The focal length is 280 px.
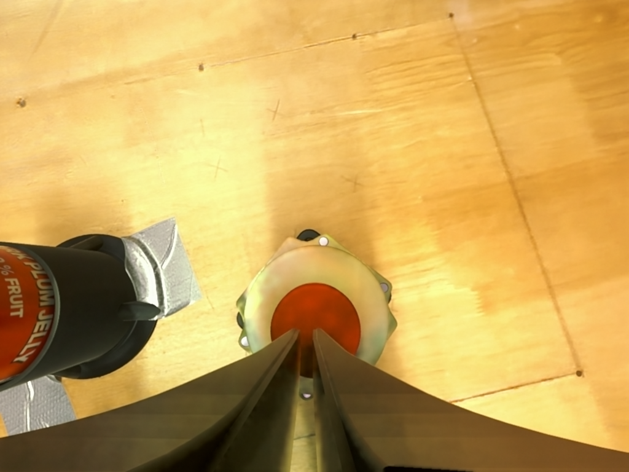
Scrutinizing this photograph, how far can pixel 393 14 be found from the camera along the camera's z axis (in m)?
0.243

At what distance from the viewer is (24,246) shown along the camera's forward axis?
0.149m

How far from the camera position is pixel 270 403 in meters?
0.040

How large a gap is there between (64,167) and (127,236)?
0.081 metres

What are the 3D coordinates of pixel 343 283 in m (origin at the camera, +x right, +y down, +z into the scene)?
(0.015, 0.025, 0.147)

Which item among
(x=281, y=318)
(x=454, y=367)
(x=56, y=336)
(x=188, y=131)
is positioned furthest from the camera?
(x=188, y=131)

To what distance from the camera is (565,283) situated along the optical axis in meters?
0.210

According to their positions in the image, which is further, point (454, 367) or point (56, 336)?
point (454, 367)

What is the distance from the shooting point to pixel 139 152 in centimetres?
22.7

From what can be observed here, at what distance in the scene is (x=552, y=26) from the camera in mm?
241

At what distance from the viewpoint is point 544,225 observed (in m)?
0.217

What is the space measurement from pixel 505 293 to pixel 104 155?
336 mm

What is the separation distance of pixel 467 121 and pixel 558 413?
0.752 ft

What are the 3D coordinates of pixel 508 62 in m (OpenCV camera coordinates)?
(0.166, -0.148, 0.236)

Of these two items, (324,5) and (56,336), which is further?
(324,5)

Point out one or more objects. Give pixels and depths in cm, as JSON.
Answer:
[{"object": "black holder", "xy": [112, 330], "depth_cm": 18.3}]

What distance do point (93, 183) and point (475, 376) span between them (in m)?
0.331

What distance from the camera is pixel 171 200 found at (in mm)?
221
